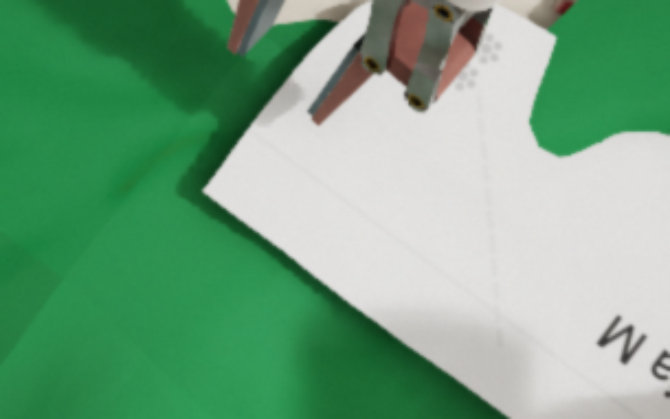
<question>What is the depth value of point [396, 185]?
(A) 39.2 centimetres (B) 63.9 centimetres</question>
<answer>A</answer>
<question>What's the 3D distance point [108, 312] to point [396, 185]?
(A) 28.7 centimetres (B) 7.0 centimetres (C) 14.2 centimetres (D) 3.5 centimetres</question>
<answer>C</answer>
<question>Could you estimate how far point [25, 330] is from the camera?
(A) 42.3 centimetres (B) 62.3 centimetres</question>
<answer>A</answer>
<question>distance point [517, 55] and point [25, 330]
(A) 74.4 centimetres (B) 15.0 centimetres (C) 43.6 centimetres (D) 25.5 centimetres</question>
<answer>D</answer>
